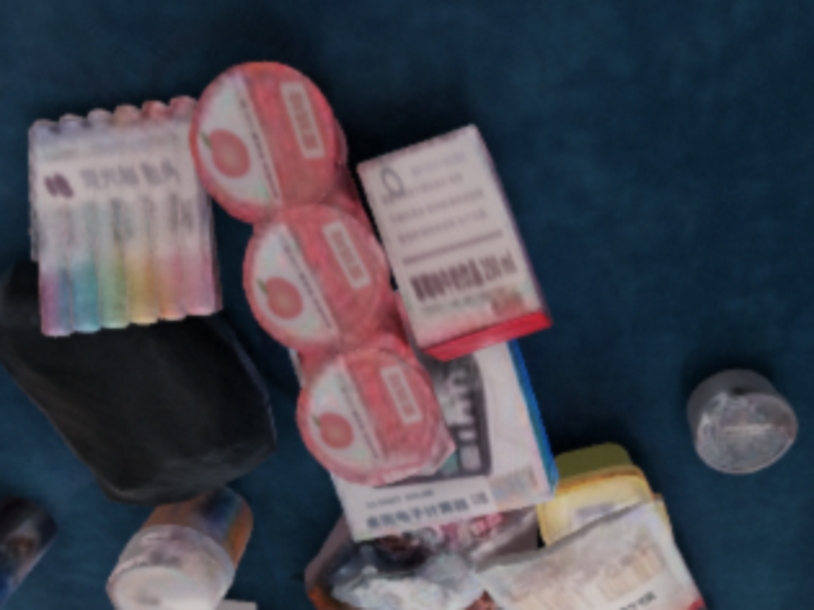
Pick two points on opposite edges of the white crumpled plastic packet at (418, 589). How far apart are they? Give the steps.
True size ≈ 8.9 cm
Edge pixels: (354, 605), (475, 576)
Size in the image = sqrt((475 - 354)^2 + (605 - 576)^2) = 124 px
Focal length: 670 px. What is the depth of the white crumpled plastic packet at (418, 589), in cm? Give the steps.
Depth = focal length * true size / size in the image = 670 * 8.9 / 124 = 48.1 cm
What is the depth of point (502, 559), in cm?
44.8
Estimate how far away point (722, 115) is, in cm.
35.5
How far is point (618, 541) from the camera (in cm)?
43.0
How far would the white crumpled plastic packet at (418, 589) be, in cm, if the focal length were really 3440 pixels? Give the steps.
Depth = focal length * true size / size in the image = 3440 * 8.9 / 124 = 246.9 cm
